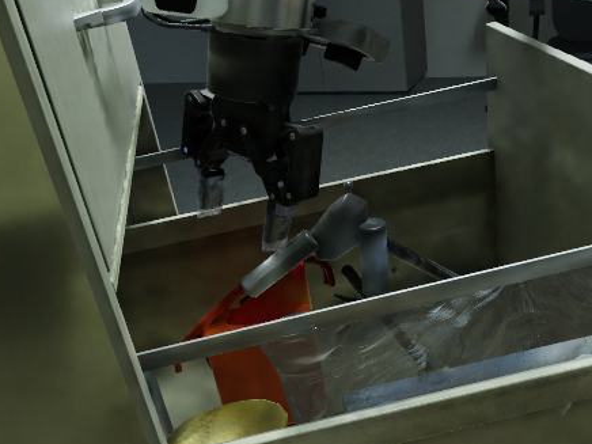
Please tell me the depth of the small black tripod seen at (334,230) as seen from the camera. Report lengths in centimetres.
51.0 cm

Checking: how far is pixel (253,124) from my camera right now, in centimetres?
54.8 cm

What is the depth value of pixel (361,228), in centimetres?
51.2 cm

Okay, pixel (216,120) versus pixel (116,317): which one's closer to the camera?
pixel (116,317)

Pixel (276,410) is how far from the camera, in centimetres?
48.6 cm

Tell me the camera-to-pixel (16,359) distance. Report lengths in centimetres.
31.1 cm

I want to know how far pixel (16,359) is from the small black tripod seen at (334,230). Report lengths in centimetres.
26.0 cm

